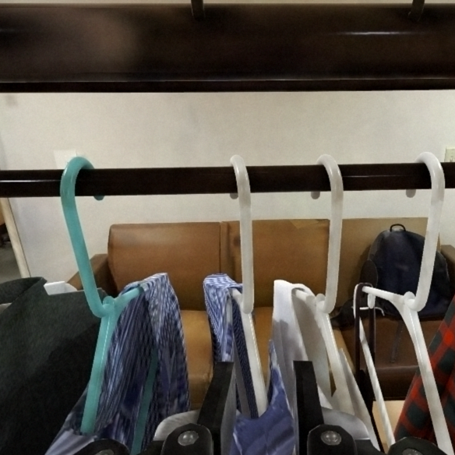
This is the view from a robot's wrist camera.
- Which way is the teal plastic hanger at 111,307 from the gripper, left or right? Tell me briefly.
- Going by the photo, left.
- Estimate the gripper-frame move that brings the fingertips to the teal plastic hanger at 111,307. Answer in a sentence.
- In the gripper's frame, the offset from the fingertips to the teal plastic hanger at 111,307 is 0.107 meters left, 0.011 meters down and 0.106 meters forward.
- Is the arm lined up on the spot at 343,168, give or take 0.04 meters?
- no
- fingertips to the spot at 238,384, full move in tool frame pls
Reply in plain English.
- 0.031 meters left, 0.124 meters down and 0.193 meters forward to reach the spot at 238,384.
